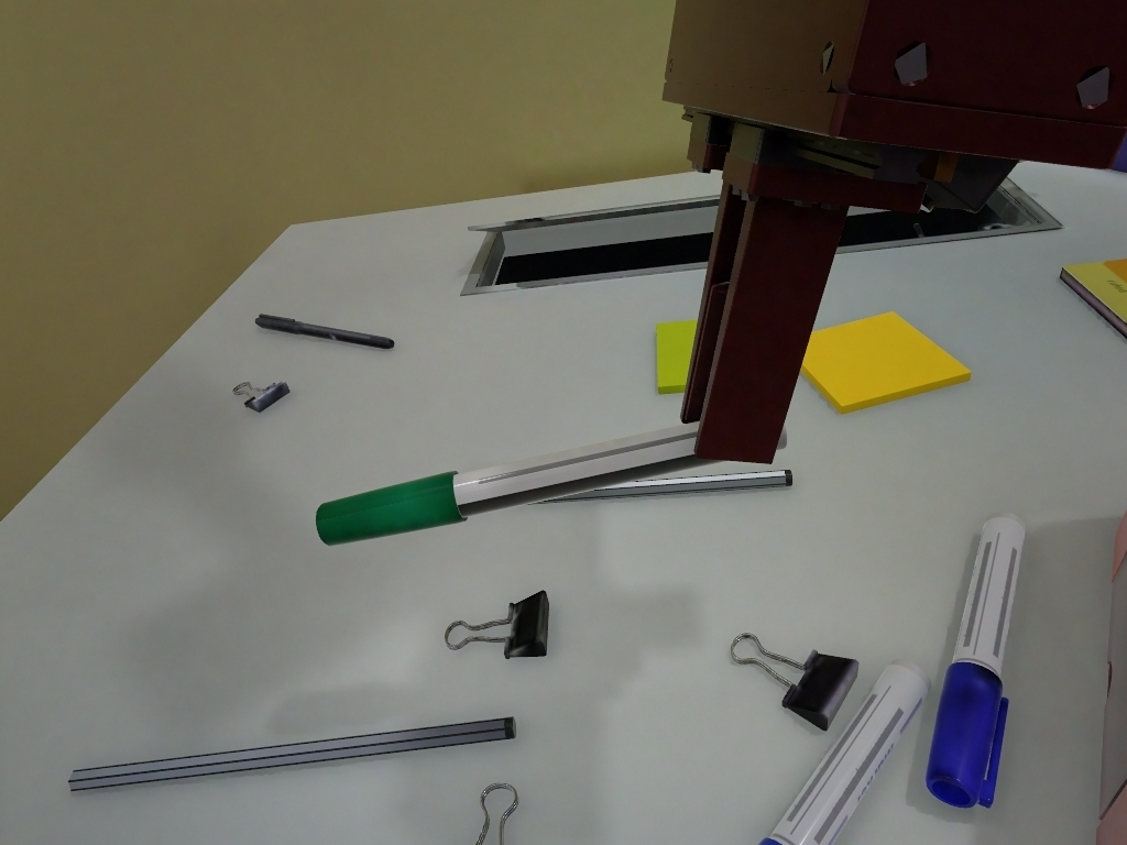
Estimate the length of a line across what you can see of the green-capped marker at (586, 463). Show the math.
Physical span ≈ 1.3 cm
Endpoints: (583, 446), (592, 490)
Span in the image = √((592 - 583)² + (490 - 446)²) = 45 px
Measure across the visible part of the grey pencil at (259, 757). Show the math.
Physical span ≈ 17.6 cm
Endpoints: (68, 781), (516, 727)
Span in the image = √((516 - 68)² + (781 - 727)²) = 451 px
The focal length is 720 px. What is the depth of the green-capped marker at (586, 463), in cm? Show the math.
Distance = focal length × physical span / span in the image = 720 × 1.3 / 45 = 20.8 cm
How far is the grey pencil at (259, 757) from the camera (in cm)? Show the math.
Distance = focal length × physical span / span in the image = 720 × 17.6 / 451 = 28.1 cm
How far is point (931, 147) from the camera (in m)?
0.103
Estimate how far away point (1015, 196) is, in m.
0.554
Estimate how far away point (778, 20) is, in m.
0.130
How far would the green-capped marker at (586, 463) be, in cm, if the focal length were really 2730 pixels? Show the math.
Distance = focal length × physical span / span in the image = 2730 × 1.3 / 45 = 78.9 cm
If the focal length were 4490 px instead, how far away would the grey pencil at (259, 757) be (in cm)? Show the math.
Distance = focal length × physical span / span in the image = 4490 × 17.6 / 451 = 175.2 cm
